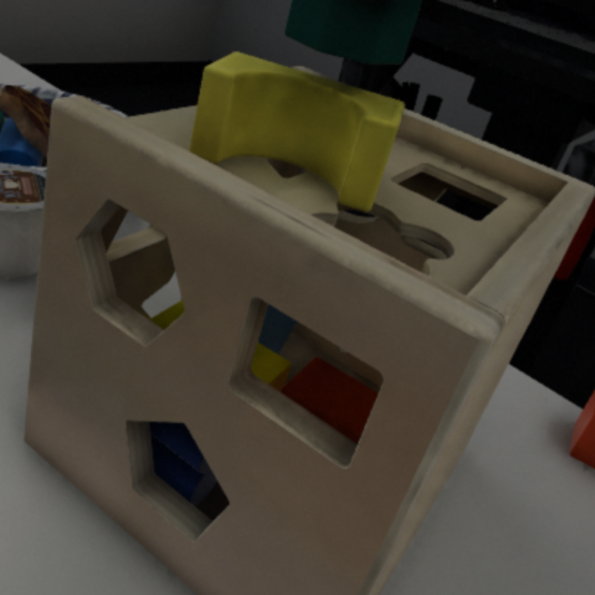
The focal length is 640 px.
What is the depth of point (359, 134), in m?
0.189
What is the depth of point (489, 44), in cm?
49.4
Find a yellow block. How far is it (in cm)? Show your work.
Position in the image: (321, 112)
Endpoints: (199, 97), (387, 158)
Size in the image = √((387 − 199)² + (158 − 97)²) = 198 px
Real size ≈ 6.0 cm
Depth = focal length × real size ÷ size in the image = 640 × 6.0 ÷ 198 = 19.4 cm
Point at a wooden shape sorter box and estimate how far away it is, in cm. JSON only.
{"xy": [416, 338], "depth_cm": 14.2}
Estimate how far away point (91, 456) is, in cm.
22.7
